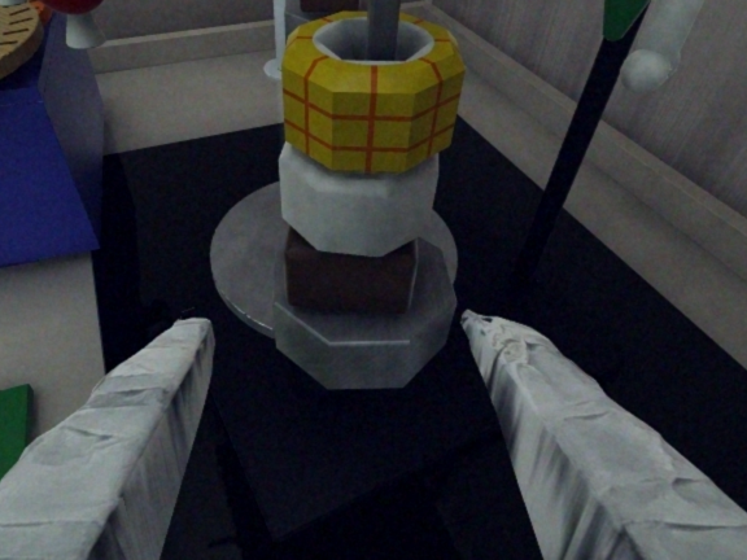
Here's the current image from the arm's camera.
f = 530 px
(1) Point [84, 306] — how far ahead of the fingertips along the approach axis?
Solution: around 7.8 inches
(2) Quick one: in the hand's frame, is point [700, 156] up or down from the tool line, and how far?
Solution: 2.1 inches down
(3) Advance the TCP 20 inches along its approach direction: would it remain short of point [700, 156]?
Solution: no
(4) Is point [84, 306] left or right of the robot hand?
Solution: left
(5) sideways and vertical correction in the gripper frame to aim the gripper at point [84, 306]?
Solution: 6.0 inches left and 4.6 inches down
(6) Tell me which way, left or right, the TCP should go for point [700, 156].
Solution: right
